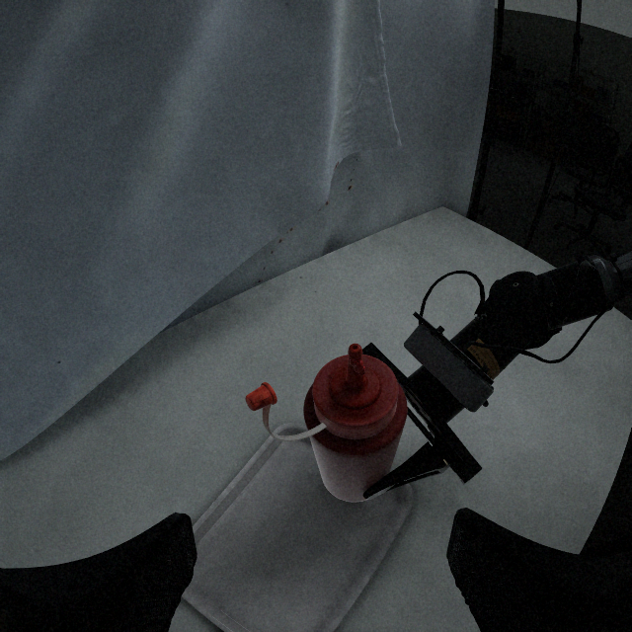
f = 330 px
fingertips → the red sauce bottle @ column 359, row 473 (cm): 13
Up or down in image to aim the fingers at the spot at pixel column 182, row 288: up
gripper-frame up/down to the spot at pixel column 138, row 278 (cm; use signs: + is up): 12
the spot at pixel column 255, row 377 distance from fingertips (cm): 39
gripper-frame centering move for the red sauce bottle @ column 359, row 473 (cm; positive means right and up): 3, -4
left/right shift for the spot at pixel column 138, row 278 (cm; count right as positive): -22
